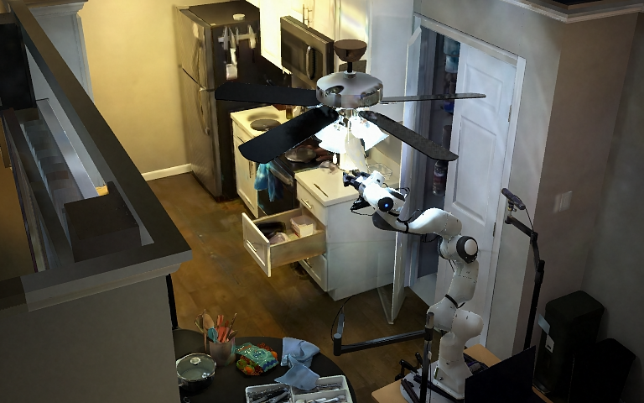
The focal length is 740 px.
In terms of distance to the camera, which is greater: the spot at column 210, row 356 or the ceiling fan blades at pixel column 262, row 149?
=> the spot at column 210, row 356
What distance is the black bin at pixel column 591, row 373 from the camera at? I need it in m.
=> 4.27 m
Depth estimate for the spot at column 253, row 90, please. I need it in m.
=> 3.43 m
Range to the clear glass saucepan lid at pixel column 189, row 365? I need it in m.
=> 3.71 m
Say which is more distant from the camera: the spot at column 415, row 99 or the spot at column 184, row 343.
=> the spot at column 184, row 343
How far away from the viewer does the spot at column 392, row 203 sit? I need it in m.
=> 3.16 m
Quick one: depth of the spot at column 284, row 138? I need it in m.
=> 2.97 m
